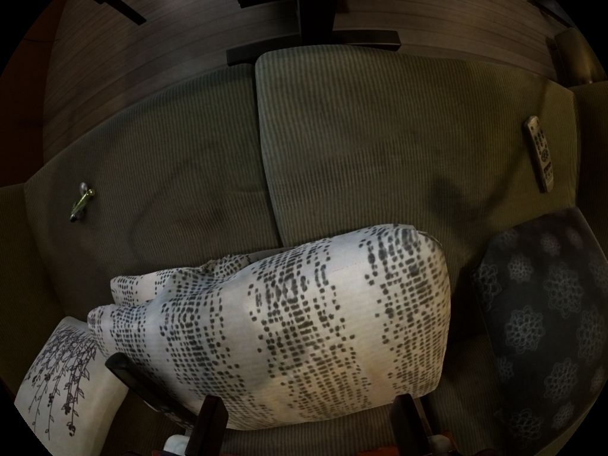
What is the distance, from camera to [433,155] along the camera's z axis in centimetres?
29.9

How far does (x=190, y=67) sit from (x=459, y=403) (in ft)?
4.235

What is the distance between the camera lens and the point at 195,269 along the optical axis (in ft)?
0.967

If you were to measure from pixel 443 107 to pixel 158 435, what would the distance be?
833mm

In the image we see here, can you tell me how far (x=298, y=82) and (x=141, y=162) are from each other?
29.3 centimetres

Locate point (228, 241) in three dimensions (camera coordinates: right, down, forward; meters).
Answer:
(-0.126, 0.022, 0.376)

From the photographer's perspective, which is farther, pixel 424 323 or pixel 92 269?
pixel 92 269

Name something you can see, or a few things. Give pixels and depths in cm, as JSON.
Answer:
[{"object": "grey pillow", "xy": [544, 295], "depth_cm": 22.5}, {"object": "black remote control", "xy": [127, 374], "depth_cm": 18.5}, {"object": "shiny toy", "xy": [87, 194], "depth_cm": 31.9}, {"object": "silver remote control", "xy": [543, 153], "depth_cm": 26.0}]

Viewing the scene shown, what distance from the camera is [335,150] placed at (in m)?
0.295

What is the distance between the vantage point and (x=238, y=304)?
0.222 m

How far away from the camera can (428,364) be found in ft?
0.730

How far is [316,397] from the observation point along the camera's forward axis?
21.4 centimetres

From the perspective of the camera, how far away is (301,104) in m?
0.277

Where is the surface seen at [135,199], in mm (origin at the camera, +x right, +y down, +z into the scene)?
(-304, -52, 343)

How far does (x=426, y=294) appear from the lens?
0.206m

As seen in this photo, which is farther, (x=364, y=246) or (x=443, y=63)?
(x=443, y=63)

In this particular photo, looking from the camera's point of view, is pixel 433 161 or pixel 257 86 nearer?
pixel 257 86

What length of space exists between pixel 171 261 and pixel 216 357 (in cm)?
23.7
